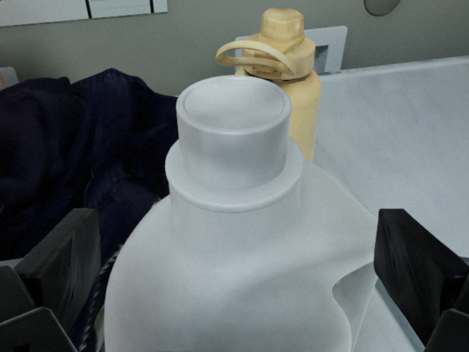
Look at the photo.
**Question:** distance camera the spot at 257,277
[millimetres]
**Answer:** The z-distance from the camera to the spot at 257,277 is 162 mm.

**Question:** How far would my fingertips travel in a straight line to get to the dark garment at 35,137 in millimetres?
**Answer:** The Euclidean distance from the gripper fingertips to the dark garment at 35,137 is 276 mm.

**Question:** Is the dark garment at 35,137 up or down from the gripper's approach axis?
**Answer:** In gripper coordinates, pointing straight at the dark garment at 35,137 requires the gripper to move down.

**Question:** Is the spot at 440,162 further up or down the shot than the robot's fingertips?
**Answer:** In the shot, the spot at 440,162 appears further up.

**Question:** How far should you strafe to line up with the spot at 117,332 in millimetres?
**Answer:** Laterally, the spot at 117,332 lies away from the gripper tips by 58 mm to the left.

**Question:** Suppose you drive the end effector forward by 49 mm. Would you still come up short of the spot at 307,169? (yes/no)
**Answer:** yes

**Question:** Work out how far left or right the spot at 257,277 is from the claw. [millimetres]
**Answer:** Lining my fingers up with the spot at 257,277 takes a sideways move of 9 mm to the right.

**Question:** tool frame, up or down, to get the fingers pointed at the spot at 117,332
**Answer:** To aim directly at the spot at 117,332, the end effector must shift, in its own frame, down.

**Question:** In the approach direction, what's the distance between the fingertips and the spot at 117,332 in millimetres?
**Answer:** The approach-axis offset between the TCP and the spot at 117,332 is 40 mm.

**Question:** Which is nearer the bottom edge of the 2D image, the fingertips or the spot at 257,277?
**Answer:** The spot at 257,277 is closer to the bottom edge than the fingertips.

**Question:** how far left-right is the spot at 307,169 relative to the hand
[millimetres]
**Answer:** To be in line with the spot at 307,169, the fingertips should slide 41 mm to the right.

